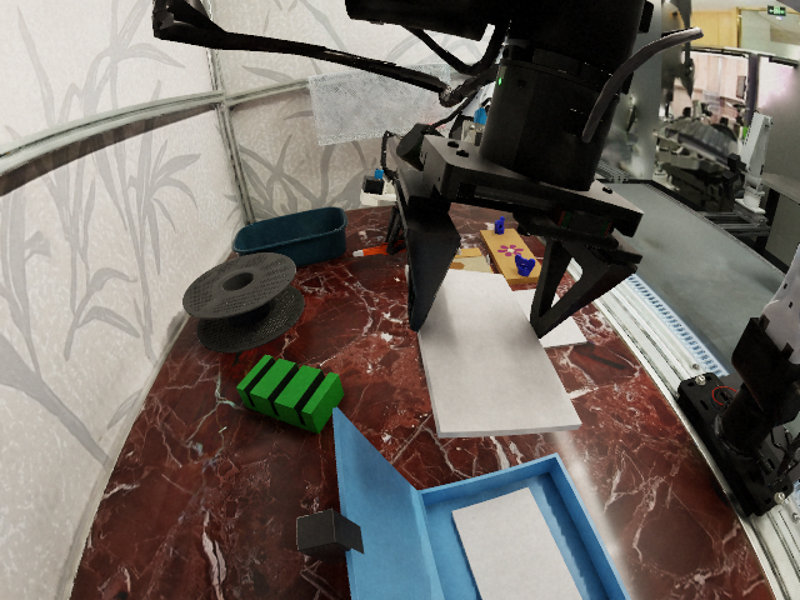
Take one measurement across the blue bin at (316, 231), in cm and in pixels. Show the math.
Real size: about 21.8 cm
Opposite edges: (236, 252), (345, 230)
Size in the image = sqrt((345 - 236)^2 + (252 - 230)^2) = 111 px
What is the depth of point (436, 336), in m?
0.206
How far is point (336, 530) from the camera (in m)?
0.142
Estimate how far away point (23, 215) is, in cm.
27.7
